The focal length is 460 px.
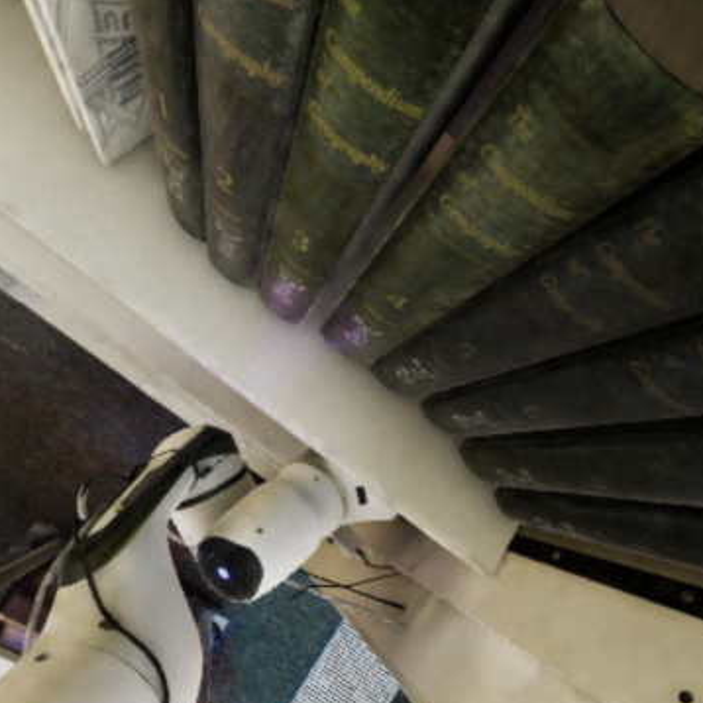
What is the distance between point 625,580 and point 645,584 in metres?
0.013

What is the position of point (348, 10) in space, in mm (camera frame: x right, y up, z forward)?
(-2, 88, 135)

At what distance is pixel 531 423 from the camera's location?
0.283m

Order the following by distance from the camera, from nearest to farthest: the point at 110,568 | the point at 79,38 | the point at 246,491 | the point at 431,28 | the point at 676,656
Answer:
1. the point at 431,28
2. the point at 676,656
3. the point at 79,38
4. the point at 110,568
5. the point at 246,491

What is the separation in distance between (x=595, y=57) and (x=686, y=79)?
21mm

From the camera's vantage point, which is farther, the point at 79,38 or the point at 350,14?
the point at 79,38

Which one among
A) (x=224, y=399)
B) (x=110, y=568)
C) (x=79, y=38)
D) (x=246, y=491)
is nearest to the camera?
(x=79, y=38)

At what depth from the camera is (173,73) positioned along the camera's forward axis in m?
0.217

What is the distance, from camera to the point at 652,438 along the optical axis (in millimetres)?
218

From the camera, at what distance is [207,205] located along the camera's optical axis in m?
0.288

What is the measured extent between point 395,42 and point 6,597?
5.181 ft

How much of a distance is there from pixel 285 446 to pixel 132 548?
42.4cm

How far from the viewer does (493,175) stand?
159 mm

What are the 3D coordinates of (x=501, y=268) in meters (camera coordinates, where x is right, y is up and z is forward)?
(0.060, 0.031, 0.198)

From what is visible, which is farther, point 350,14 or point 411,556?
point 411,556

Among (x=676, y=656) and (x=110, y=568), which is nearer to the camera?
(x=676, y=656)

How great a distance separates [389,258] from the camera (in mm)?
233

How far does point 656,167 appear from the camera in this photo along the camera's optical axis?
134 mm

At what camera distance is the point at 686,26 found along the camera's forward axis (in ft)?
0.399

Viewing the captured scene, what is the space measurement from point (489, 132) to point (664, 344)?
10.3cm

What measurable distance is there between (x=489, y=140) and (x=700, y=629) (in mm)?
266

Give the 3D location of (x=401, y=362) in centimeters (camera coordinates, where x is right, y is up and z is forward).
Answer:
(3.3, -1.3, 32.6)

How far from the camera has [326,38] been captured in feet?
0.486
